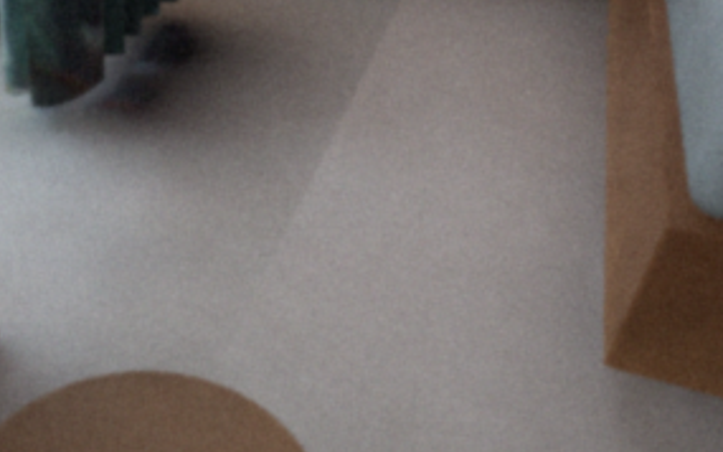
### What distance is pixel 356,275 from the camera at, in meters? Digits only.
1.64

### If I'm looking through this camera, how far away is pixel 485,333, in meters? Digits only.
1.57

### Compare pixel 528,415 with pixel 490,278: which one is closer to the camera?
pixel 528,415

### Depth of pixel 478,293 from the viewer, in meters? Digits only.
1.65

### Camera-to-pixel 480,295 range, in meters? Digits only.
1.65

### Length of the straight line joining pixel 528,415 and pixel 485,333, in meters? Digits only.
0.18

